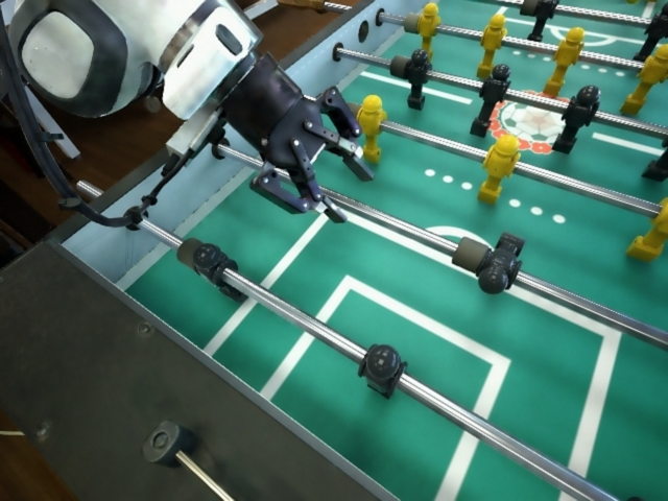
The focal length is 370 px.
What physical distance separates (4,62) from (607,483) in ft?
1.80

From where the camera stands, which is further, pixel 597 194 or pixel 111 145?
pixel 111 145

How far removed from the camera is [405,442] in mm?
350

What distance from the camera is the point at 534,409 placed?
0.36 metres

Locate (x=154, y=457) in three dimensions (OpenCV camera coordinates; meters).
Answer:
(-0.110, 0.127, 0.225)

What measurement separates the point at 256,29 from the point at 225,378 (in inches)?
11.54

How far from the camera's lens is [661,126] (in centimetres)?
45.8

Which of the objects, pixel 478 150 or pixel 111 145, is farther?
pixel 111 145

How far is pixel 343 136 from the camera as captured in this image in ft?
1.35

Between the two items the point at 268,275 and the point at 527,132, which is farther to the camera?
the point at 527,132

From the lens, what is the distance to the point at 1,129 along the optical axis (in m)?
0.75

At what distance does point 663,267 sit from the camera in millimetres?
435

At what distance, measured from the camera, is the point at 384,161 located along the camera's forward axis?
1.912 feet

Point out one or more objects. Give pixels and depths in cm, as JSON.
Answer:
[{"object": "foosball rod", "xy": [498, 165], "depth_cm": 43.8}]

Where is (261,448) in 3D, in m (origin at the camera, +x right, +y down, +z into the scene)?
(-0.050, 0.137, 0.254)

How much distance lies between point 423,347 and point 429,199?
222mm

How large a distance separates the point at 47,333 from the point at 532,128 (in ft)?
2.28

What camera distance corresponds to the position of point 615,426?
343 mm
